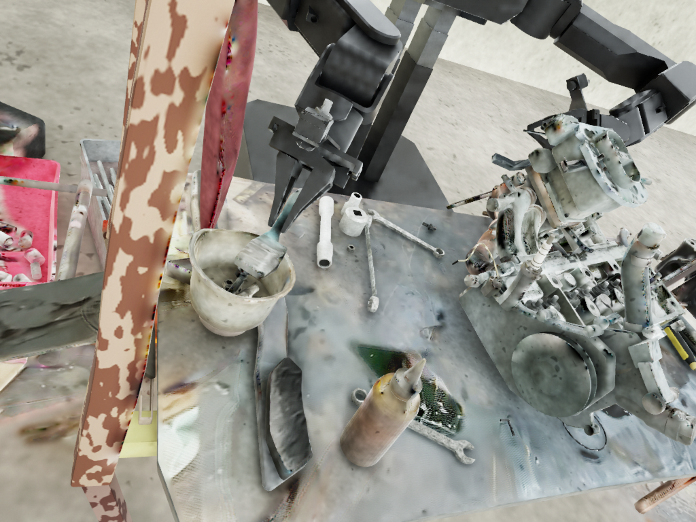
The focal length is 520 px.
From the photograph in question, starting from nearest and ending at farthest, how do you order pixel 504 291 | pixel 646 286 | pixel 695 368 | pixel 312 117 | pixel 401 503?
pixel 312 117, pixel 401 503, pixel 646 286, pixel 504 291, pixel 695 368

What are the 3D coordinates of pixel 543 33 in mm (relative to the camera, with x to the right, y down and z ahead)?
(431, -501, 1154)

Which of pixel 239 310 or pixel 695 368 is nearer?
pixel 239 310

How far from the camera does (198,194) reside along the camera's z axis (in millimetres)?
721

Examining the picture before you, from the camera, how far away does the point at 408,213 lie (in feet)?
3.023

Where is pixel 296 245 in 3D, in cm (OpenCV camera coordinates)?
(-7.4, -2.3, 74.8)

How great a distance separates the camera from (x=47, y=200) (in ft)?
4.351

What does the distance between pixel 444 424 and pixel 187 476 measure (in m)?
0.295

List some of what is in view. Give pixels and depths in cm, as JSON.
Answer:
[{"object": "silver wrench", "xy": [457, 448], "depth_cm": 58.5}, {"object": "brown oil bottle", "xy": [358, 446], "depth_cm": 51.2}, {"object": "silver socket extension", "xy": [326, 262], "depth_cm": 72.4}, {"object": "grey carburetor", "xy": [576, 192], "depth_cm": 74.7}]

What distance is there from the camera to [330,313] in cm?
67.4

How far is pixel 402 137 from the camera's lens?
5.859 feet

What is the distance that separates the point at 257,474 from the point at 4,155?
3.894 ft

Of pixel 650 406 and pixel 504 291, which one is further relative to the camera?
pixel 504 291

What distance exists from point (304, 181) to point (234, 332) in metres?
0.846

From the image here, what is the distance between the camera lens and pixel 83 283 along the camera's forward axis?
521 mm

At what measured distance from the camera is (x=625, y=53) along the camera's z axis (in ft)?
3.690

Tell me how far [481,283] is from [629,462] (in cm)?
29.8

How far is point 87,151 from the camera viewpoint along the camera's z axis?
4.346ft
